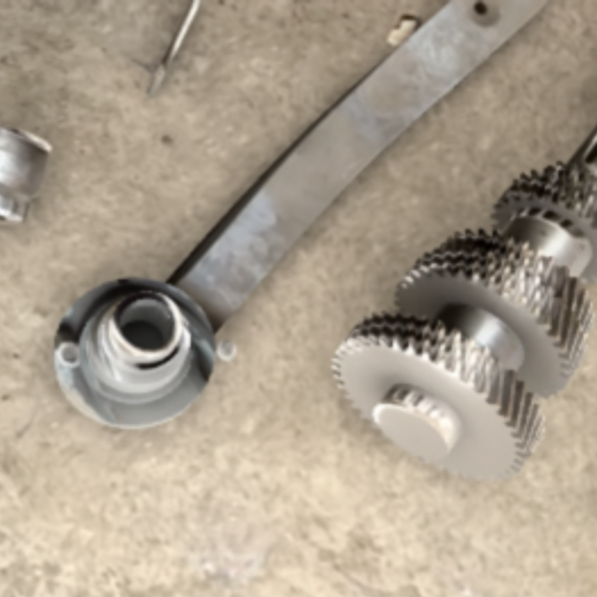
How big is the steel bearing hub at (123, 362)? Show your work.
Actual size ≈ 13.1 cm
Edges: (78, 408), (189, 297)
Size in the image = √((189 − 78)² + (408 − 297)²) = 157 px
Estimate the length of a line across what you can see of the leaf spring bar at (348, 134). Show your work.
Actual size ≈ 6.2 cm
Edges: (324, 111), (374, 160)
Size in the image = √((374 − 324)² + (160 − 111)²) = 70 px
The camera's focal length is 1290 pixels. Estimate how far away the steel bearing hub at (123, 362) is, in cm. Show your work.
Depth = focal length × actual size ÷ size in the image = 1290 × 13.1 ÷ 157 = 107.6 cm
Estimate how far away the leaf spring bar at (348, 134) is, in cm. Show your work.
Depth = focal length × actual size ÷ size in the image = 1290 × 6.2 ÷ 70 = 114.3 cm
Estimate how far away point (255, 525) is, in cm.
109.5
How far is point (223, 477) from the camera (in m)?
1.099
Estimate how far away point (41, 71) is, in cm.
114.1
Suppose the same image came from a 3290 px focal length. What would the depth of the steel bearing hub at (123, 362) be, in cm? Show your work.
Depth = focal length × actual size ÷ size in the image = 3290 × 13.1 ÷ 157 = 274.5 cm
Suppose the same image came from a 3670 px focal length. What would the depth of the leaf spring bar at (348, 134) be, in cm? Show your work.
Depth = focal length × actual size ÷ size in the image = 3670 × 6.2 ÷ 70 = 325.1 cm
